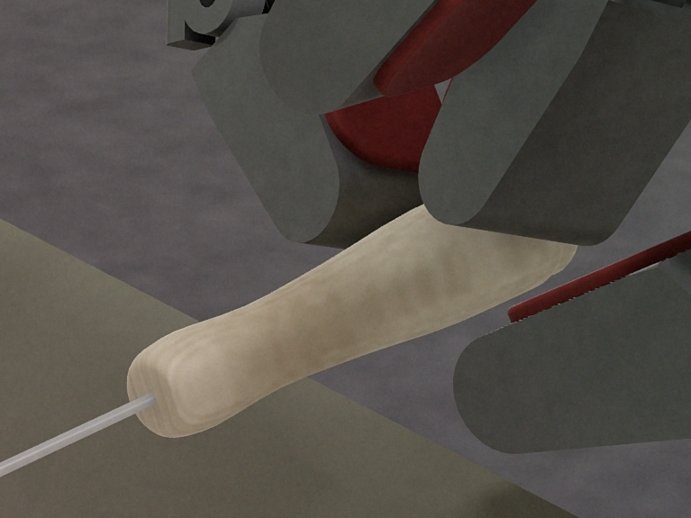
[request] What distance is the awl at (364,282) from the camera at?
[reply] The camera is 51.0 centimeters from the awl at (364,282).
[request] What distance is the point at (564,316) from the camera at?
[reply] The camera is 44.4 centimeters from the point at (564,316).
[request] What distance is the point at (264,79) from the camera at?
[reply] The camera is 55.0 centimeters from the point at (264,79).
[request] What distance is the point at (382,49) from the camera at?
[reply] The camera is 45.3 centimeters from the point at (382,49).
